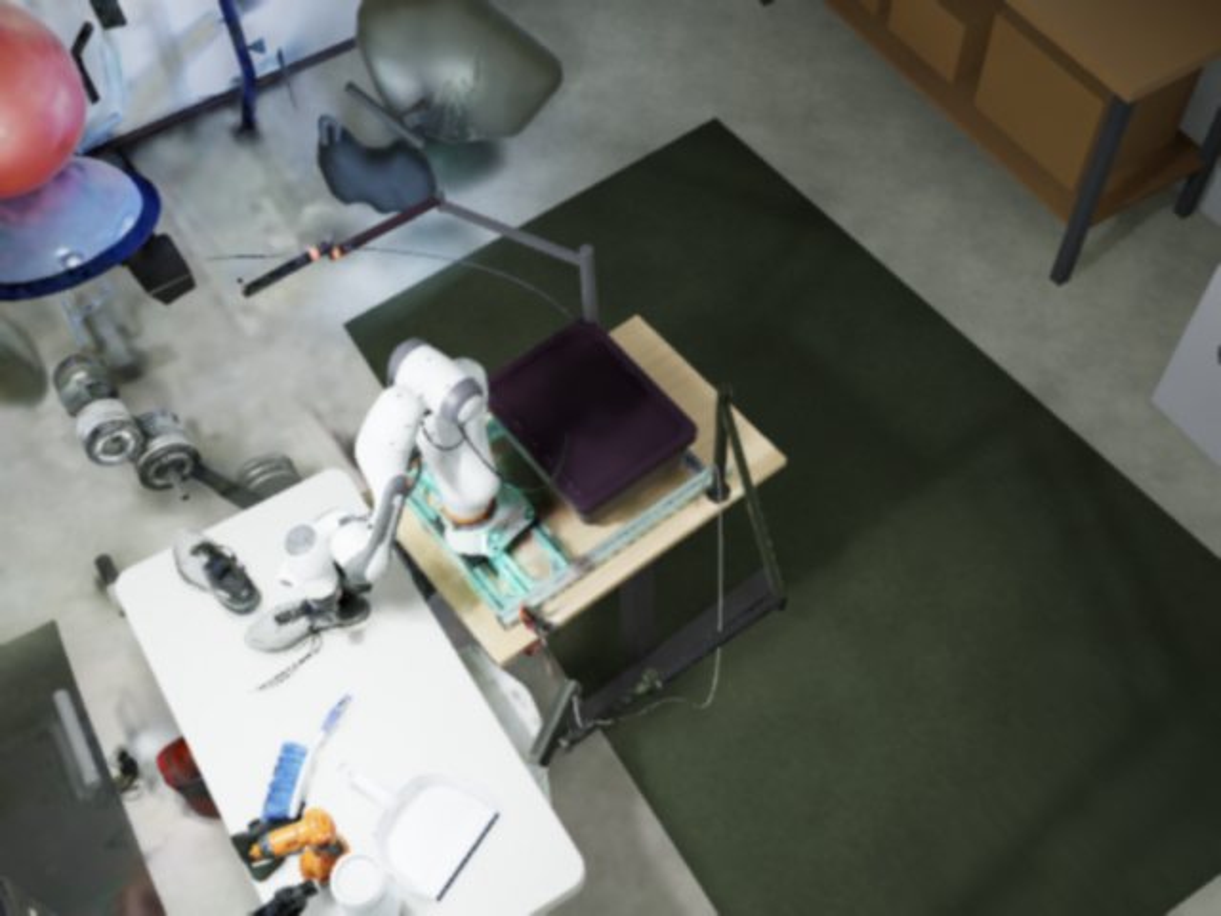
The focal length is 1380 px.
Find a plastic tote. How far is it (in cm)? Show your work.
Position in the image: (601, 455)
Opposite edges: (529, 349), (649, 486)
Size in pixels = √((649 - 529)² + (486 - 349)²) = 182 px
Actual size ≈ 47.3 cm
Distance = focal length · actual size / size in pixels = 1380 · 47.3 / 182 = 358.6 cm
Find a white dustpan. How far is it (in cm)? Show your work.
Position in the image: (441, 808)
Opposite edges: (339, 766), (469, 857)
Size in pixels = √((469 - 339)² + (857 - 766)²) = 159 px
Actual size ≈ 33.6 cm
Distance = focal length · actual size / size in pixels = 1380 · 33.6 / 159 = 291.6 cm
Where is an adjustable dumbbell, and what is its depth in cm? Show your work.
Position in the image: (103, 416)
Opposite edges: (70, 357), (123, 463)
Size in pixels = √((123 - 70)² + (463 - 357)²) = 119 px
Actual size ≈ 30.1 cm
Distance = focal length · actual size / size in pixels = 1380 · 30.1 / 119 = 349.1 cm
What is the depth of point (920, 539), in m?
4.252
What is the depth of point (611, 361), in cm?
351.6
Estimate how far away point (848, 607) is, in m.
4.129
